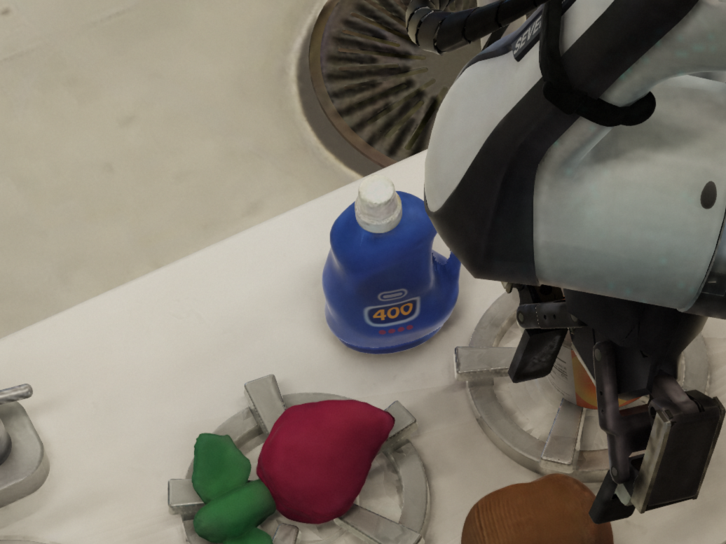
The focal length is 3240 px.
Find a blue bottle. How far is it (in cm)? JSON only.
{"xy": [399, 284], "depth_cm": 170.8}
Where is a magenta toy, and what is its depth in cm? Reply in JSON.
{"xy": [322, 465], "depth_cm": 166.0}
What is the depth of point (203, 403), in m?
1.757
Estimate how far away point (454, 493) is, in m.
1.721
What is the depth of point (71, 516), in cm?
172.3
